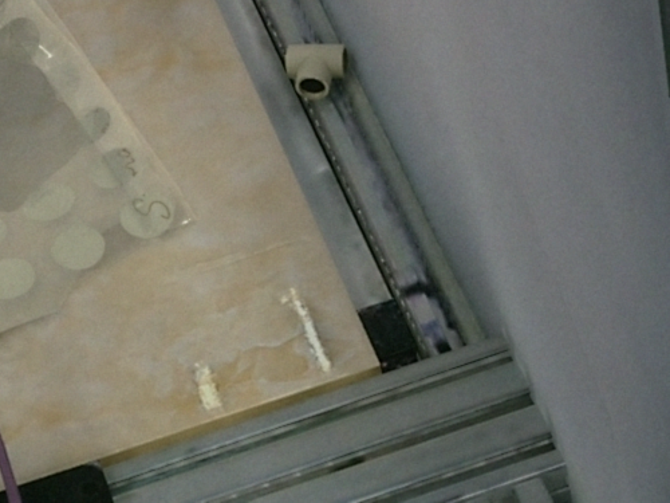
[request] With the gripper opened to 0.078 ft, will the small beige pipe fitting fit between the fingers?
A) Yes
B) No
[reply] B)
